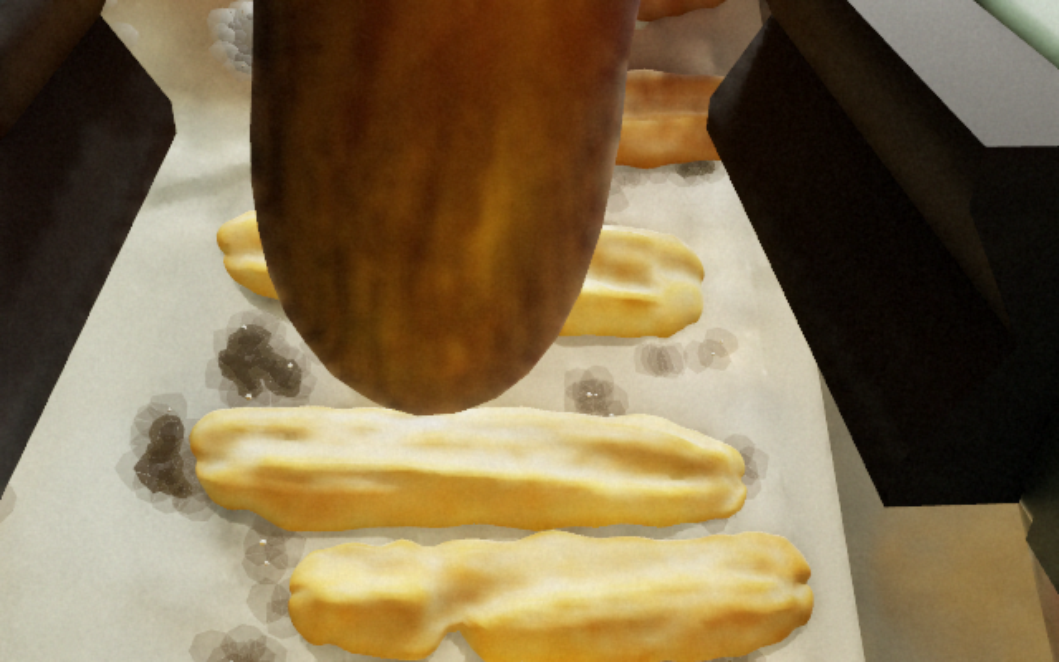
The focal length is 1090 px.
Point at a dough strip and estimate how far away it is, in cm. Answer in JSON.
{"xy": [338, 585], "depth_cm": 51.3}
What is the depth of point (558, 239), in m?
0.088
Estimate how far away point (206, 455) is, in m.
0.534
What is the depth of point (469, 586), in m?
0.534
